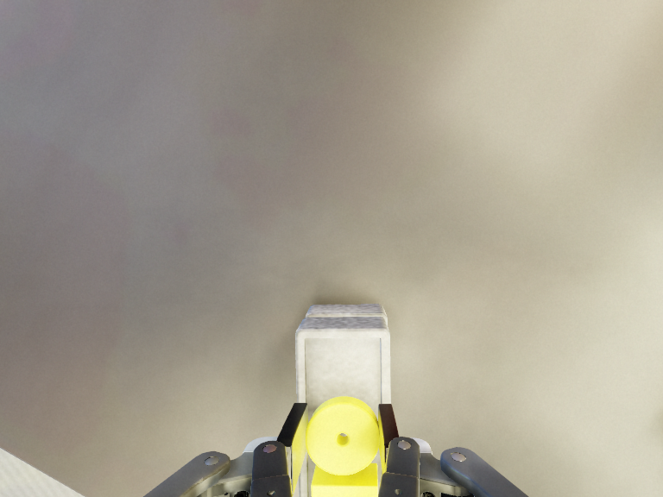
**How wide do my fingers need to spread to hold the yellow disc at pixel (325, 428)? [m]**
0.035 meters

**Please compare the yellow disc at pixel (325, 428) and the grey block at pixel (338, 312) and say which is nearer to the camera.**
The yellow disc

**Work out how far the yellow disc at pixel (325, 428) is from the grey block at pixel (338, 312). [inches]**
2.6 inches

